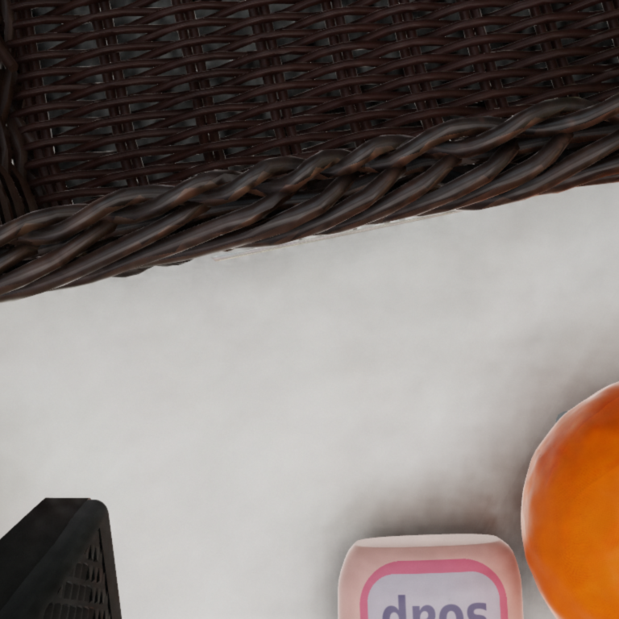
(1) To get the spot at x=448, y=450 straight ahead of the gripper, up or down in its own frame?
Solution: You'd move down.
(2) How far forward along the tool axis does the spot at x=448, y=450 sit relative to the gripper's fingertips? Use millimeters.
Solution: The spot at x=448, y=450: 154mm.
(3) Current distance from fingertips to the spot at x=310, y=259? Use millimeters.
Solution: Around 191mm, I'd say.
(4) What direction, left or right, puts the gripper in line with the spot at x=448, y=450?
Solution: Easy: right.
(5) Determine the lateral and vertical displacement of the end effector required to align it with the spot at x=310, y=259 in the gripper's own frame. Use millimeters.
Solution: Move the gripper 14mm to the left and 42mm down.
